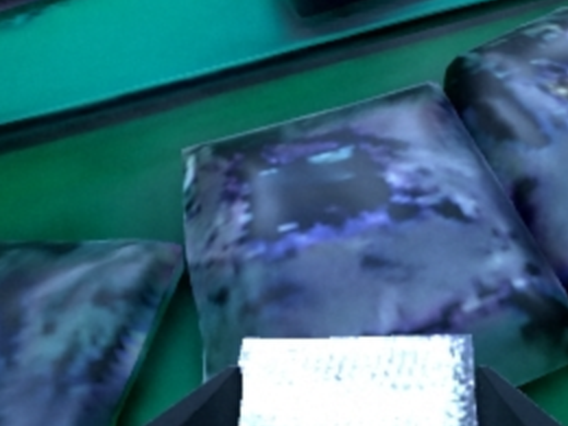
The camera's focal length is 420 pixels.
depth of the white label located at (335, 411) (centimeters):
10
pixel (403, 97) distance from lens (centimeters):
21
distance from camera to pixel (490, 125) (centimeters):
19
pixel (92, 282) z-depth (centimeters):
20
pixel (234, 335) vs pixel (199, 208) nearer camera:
pixel (234, 335)
